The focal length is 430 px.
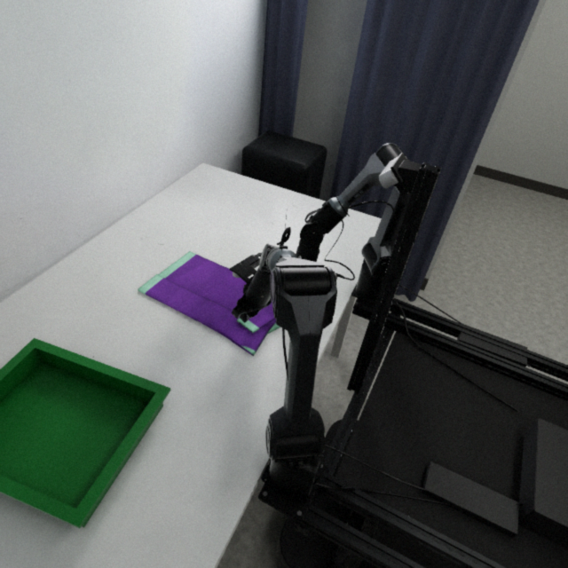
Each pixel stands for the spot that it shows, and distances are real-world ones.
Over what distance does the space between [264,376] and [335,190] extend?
1376 mm

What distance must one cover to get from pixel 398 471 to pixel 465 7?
157.4cm

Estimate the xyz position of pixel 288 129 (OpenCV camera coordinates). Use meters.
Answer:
(0.024, -0.749, 2.103)

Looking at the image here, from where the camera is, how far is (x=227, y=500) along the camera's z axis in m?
0.814

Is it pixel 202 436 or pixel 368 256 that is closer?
pixel 202 436

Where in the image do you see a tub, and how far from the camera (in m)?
(56, 435), 0.871 m

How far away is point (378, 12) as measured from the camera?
5.524 feet

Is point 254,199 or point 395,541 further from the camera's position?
point 254,199

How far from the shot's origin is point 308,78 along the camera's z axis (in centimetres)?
210.3

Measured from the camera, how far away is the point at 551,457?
0.913m

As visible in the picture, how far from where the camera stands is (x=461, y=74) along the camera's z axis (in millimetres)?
1658

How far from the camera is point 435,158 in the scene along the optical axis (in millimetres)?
1901

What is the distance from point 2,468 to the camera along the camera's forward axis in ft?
2.668

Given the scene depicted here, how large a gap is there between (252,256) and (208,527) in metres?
0.580

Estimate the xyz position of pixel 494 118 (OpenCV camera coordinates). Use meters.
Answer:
(0.906, -0.711, 1.868)

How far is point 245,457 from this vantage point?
2.888ft

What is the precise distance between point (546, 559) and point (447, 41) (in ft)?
5.429
